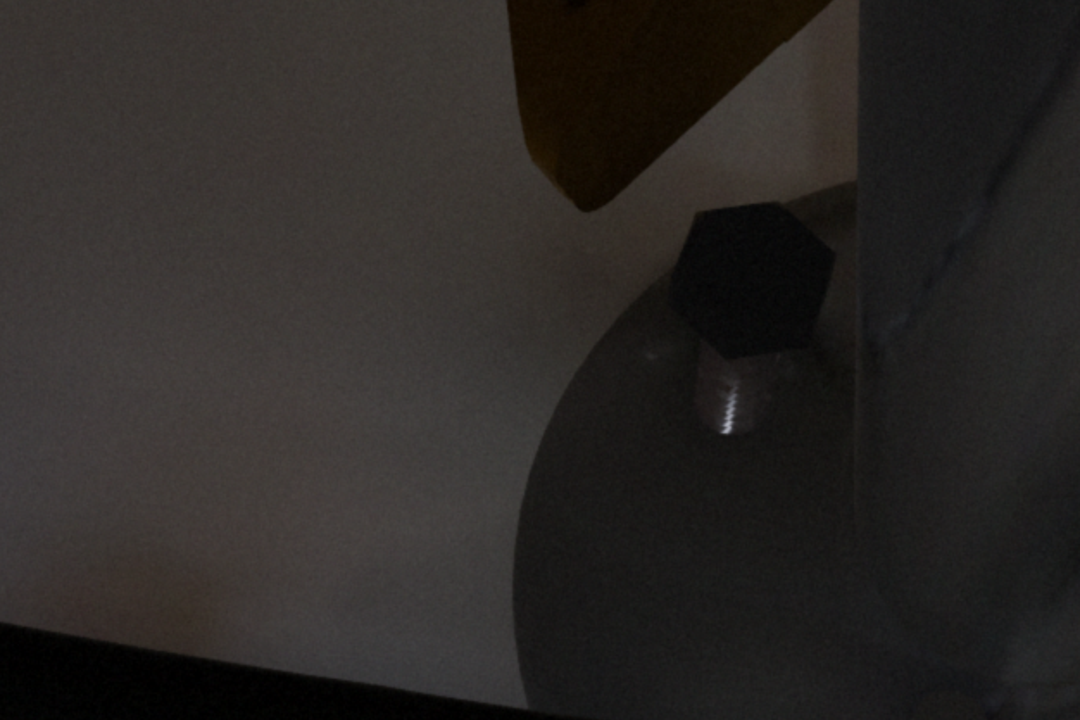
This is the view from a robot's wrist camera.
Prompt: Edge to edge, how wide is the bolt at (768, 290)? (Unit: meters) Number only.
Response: 0.010

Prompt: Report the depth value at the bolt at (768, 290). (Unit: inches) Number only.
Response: 5.5

